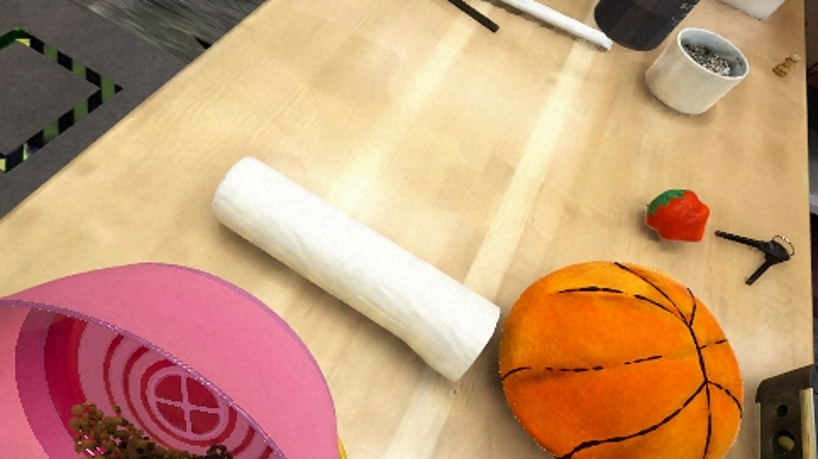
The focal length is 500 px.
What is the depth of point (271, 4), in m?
0.53
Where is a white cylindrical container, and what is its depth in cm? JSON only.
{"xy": [693, 92], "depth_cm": 53.2}
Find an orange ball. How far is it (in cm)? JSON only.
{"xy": [613, 370], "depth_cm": 26.7}
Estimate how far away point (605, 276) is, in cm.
29.9
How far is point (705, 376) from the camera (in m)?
0.27
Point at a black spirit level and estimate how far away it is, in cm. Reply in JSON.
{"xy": [783, 429], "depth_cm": 35.5}
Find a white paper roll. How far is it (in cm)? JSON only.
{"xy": [375, 276], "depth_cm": 32.4}
